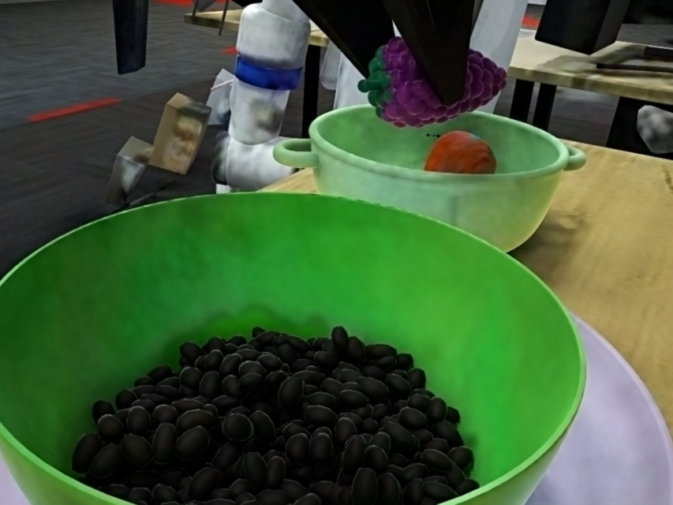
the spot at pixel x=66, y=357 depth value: 20 cm.
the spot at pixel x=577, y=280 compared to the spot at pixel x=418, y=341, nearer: The spot at pixel x=418, y=341.
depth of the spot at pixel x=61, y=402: 19 cm.
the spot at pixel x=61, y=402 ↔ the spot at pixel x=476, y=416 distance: 13 cm.
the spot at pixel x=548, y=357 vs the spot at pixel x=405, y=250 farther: The spot at pixel x=405, y=250.
